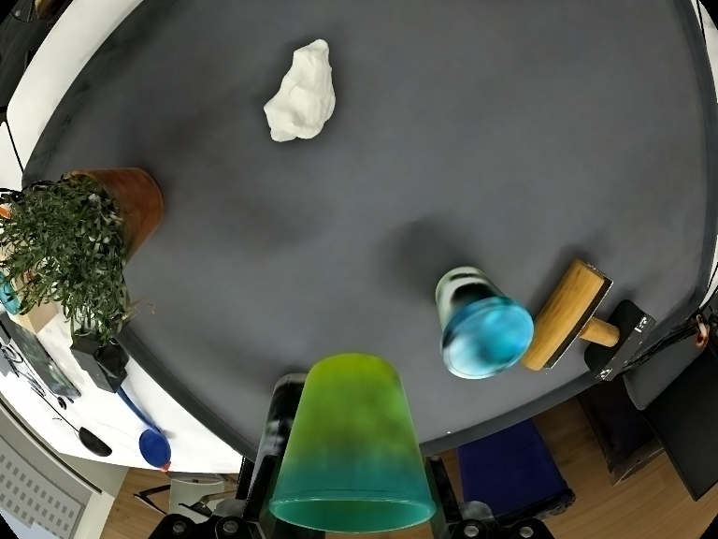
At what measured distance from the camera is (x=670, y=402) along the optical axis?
68.1cm

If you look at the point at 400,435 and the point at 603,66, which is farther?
the point at 603,66

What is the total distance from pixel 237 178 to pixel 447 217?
17.0 cm

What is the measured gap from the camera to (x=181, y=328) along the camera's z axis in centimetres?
28.9

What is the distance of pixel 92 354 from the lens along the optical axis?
0.903 ft

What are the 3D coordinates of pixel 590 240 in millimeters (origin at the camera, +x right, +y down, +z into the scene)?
(233, -29, 238)

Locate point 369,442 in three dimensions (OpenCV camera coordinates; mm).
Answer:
(4, 61, 94)

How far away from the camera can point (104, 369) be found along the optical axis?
292mm

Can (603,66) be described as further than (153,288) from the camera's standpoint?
No

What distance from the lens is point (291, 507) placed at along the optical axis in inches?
3.96

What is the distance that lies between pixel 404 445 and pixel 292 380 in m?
0.226

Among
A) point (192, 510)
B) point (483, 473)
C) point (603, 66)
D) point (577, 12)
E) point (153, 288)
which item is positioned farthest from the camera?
point (483, 473)

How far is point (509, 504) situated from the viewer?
0.931 m

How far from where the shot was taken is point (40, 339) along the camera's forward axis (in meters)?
0.342

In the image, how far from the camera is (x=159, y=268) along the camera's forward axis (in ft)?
0.830

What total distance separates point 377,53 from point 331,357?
0.200 meters

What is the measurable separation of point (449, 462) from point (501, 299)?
6.156ft
